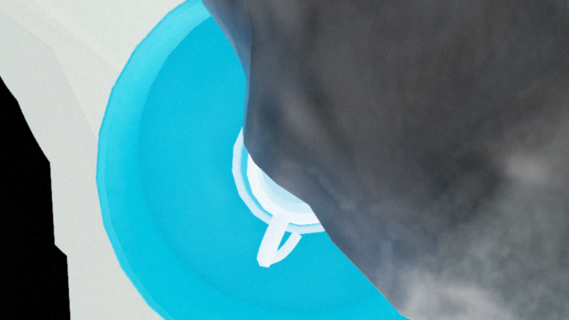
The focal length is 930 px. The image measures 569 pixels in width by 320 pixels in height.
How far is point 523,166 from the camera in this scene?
0.077m

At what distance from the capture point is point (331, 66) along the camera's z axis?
8.9 centimetres

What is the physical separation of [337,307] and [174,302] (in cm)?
3.1

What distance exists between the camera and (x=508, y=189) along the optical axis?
0.080 m

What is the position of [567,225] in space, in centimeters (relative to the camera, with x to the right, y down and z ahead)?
(2.5, 0.6, 8.2)

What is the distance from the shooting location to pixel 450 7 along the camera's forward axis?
2.88 inches

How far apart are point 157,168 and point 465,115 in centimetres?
8.2

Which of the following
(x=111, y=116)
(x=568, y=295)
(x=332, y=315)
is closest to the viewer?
(x=568, y=295)

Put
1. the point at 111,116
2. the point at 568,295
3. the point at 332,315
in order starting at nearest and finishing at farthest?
the point at 568,295 → the point at 111,116 → the point at 332,315

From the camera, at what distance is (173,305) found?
133 millimetres

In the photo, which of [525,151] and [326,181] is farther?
[326,181]

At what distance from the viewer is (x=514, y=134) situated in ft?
0.243

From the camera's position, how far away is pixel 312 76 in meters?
0.092

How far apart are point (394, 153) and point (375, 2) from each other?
14mm

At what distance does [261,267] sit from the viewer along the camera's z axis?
0.498ft

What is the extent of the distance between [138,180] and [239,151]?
20 mm

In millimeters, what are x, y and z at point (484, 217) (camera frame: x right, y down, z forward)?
(18, 5, 84)

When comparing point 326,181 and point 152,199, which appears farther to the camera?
point 152,199

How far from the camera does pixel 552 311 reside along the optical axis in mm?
92

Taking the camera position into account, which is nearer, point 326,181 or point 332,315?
point 326,181

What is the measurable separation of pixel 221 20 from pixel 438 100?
0.040m

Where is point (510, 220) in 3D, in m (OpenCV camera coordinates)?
(0.020, 0.005, 0.083)
